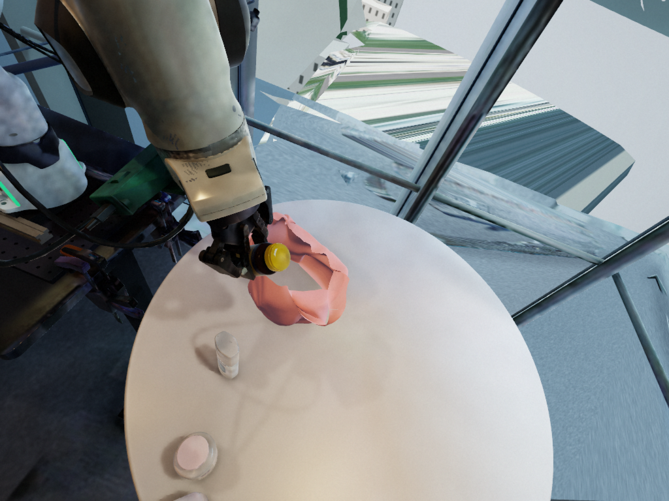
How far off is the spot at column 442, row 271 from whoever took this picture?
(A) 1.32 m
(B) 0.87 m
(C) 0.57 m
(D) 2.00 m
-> (B) 0.87 m
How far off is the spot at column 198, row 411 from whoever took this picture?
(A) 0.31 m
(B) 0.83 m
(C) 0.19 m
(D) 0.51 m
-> (D) 0.51 m
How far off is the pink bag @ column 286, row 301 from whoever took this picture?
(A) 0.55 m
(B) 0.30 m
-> (A) 0.55 m
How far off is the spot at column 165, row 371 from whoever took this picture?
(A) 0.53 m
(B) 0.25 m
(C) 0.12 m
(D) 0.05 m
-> (A) 0.53 m
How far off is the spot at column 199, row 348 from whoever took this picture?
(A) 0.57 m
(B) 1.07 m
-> (A) 0.57 m
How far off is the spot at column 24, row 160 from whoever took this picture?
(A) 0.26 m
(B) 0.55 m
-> (B) 0.55 m
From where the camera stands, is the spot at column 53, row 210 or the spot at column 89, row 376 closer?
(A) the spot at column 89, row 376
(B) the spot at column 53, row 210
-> (B) the spot at column 53, row 210
